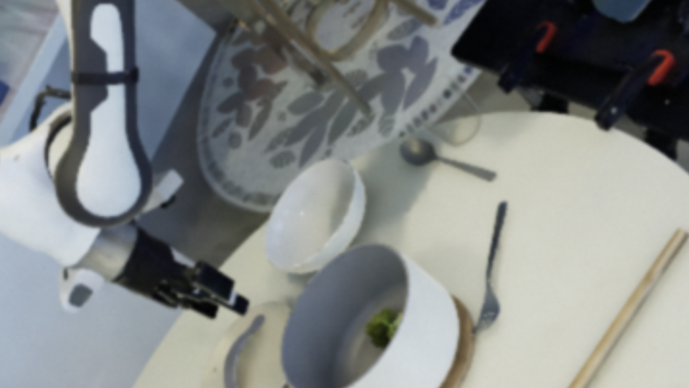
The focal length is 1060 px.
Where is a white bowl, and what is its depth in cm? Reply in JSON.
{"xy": [332, 217], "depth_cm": 152.7}
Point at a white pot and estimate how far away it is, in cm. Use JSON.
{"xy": [354, 292], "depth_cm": 131.3}
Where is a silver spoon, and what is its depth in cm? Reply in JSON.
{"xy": [421, 147], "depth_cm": 145.5}
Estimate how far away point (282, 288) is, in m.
1.55
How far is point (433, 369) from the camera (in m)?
1.17
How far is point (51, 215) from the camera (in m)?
1.15
